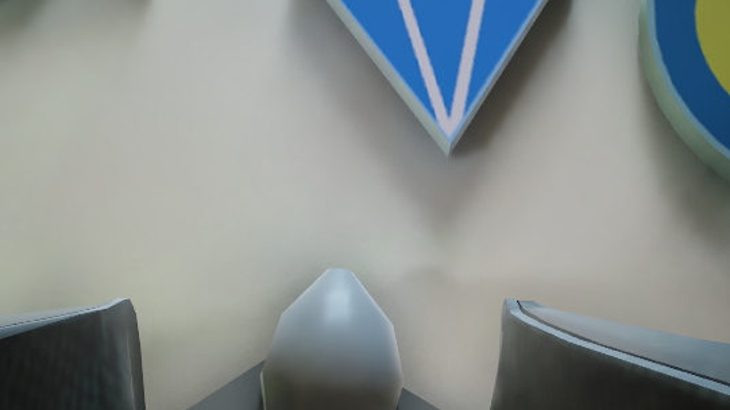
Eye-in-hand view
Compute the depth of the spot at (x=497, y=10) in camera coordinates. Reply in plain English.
Depth: 11.8 cm.

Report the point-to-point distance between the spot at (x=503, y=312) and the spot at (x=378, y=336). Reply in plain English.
About 2.4 cm, straight-line.

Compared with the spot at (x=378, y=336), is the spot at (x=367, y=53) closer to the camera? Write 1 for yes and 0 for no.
0

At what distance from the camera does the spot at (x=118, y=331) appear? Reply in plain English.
Looks like 6.8 cm.

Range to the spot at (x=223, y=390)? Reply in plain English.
I'd say 9.6 cm.

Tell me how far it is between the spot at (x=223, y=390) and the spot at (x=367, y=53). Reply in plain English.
About 5.0 cm.

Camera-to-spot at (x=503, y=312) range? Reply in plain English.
Its depth is about 7.0 cm.

